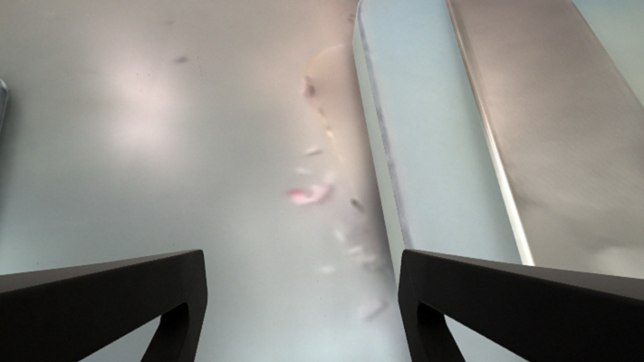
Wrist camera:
Taken left-right from the claw, the spot at [436, 18] is located 9 centimeters right.
Taken left-right from the claw, the spot at [363, 21] is located 4 centimeters right.
Taken left-right from the claw, the spot at [416, 247] is located 5 centimeters right.
For the arm to point straight at the spot at [436, 18], its up/down shift in the gripper's own frame is 8 centimeters up.
Seen from the wrist camera, the spot at [363, 21] sits off the gripper axis vertically, at 8 centimeters up.
The distance between the lens and the spot at [363, 21] is 24 centimeters.
Looking down the gripper's axis, the fingertips are behind the spot at [436, 18] by 19 centimeters.
